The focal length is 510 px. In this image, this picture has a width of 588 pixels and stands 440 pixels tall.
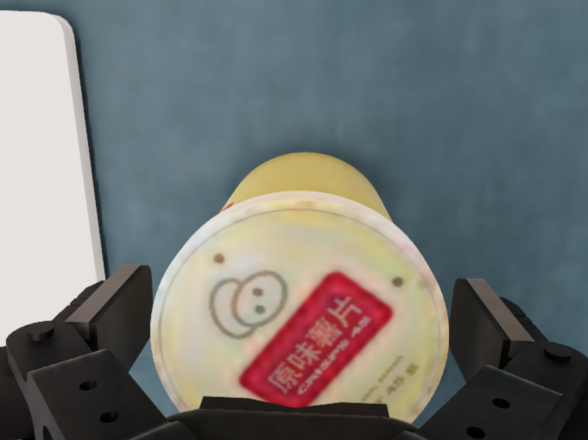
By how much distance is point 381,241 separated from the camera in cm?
11.3

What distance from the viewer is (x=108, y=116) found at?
195mm

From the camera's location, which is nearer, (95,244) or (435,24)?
(435,24)

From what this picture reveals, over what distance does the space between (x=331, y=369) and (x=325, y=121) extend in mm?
101

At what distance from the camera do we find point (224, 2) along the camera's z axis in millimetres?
183

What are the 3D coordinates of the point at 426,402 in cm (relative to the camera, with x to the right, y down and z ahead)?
(3.2, 4.4, 12.3)

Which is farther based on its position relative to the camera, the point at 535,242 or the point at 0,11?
the point at 535,242

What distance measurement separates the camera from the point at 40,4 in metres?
0.185

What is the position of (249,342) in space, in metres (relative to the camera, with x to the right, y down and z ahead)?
(-0.011, 0.029, 0.121)

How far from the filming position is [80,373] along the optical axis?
8.0 cm

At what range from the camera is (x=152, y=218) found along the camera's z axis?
0.206 metres

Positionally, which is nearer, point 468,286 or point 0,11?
point 468,286

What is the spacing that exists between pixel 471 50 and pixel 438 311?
0.111 metres

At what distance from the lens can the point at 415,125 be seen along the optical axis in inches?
7.54

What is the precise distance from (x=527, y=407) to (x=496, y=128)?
13.9cm

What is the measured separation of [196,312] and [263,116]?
0.314ft

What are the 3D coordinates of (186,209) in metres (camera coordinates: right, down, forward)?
(-0.043, -0.004, 0.204)

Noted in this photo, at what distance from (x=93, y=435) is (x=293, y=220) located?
0.060 metres

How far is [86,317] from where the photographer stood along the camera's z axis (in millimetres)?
110

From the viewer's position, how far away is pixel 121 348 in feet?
0.405

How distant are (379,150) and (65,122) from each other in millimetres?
117

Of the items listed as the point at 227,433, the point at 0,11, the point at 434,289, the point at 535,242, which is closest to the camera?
the point at 227,433

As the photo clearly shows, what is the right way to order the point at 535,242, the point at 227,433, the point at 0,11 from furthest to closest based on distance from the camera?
the point at 535,242 > the point at 0,11 > the point at 227,433
